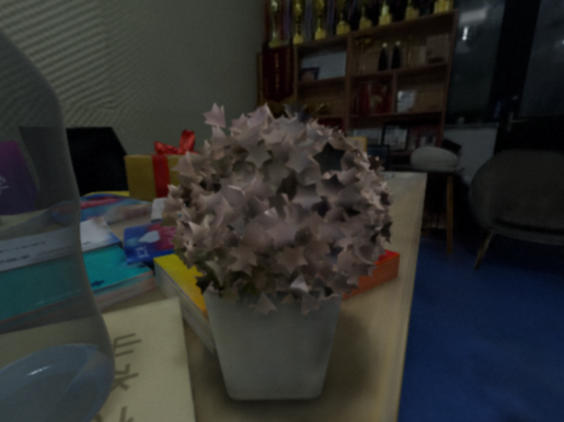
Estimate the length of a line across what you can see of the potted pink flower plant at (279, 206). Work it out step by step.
Physical span: about 12.5 cm
Opposite edges: (215, 344), (318, 124)
Span in pixels = sqrt((318 - 215)^2 + (344 - 124)^2) = 243 px
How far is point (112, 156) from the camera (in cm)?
161.2
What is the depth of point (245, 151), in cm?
13.1
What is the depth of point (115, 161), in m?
1.61
